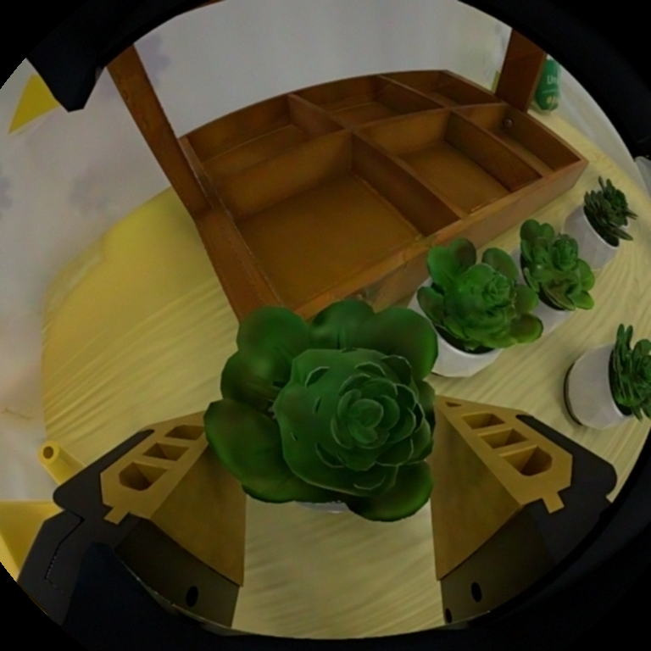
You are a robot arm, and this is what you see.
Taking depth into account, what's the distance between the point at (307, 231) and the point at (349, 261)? Straight line: 42 mm.
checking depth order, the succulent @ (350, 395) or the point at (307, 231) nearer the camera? Should be the succulent @ (350, 395).
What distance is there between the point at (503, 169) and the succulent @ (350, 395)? That's roughly 277 mm.
